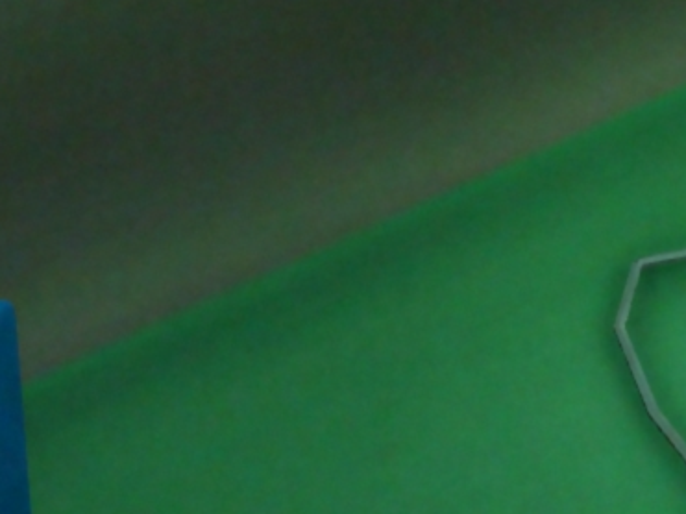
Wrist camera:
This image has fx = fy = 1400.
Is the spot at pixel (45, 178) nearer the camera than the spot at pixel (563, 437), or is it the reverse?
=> It's the spot at pixel (563, 437).
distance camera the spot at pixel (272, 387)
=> It's roughly 26.5 cm from the lens.
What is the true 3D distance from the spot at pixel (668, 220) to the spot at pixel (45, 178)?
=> They're about 12.6 cm apart.
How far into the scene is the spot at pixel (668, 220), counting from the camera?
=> About 27.4 cm from the camera.
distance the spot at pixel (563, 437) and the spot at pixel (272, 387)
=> It's about 5.5 cm.
